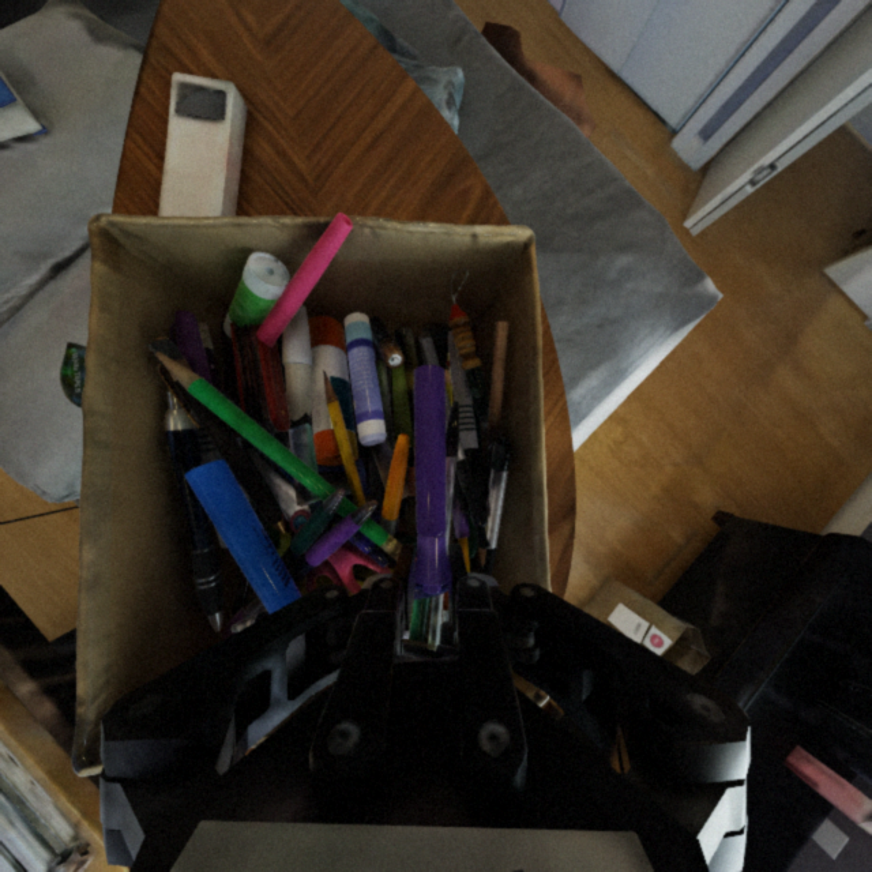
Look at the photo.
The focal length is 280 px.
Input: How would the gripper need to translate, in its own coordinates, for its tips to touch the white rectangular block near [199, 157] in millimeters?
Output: left 176 mm, up 277 mm, forward 69 mm
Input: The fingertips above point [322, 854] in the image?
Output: yes
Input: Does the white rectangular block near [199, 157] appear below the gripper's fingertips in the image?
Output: no
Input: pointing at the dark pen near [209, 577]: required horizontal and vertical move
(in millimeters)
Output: left 126 mm, down 12 mm
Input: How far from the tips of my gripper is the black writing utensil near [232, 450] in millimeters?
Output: 126 mm
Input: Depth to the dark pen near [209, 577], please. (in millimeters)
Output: 161 mm
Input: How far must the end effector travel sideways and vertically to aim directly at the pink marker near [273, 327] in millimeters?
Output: left 93 mm, up 131 mm
